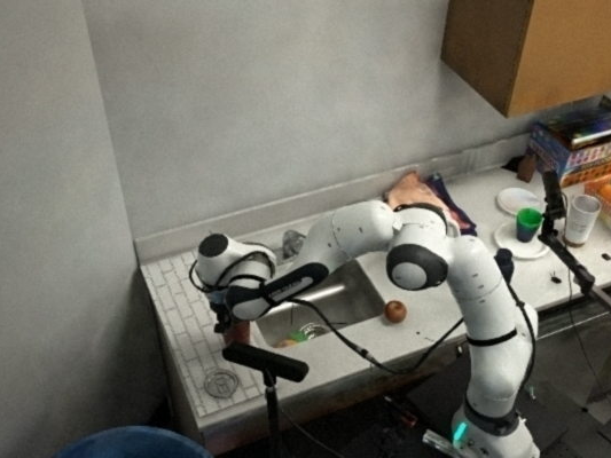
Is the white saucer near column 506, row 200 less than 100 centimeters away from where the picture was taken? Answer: No
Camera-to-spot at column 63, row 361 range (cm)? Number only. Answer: 205
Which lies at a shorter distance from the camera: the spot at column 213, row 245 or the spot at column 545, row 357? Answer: spot at column 213, row 245
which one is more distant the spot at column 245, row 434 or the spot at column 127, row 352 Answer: spot at column 127, row 352
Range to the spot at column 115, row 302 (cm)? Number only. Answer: 222
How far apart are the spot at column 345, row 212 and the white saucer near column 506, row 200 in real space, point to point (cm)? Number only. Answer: 117
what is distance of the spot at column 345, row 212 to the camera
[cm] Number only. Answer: 150
